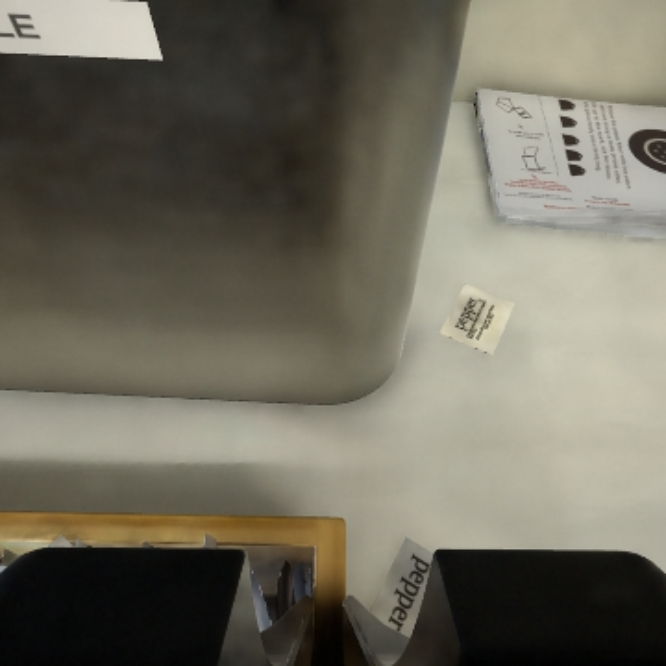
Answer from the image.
Query: how far to the pepper packet at [474, 319] from the fingertips
I need it in centimeters.
Result: That's about 16.6 cm.
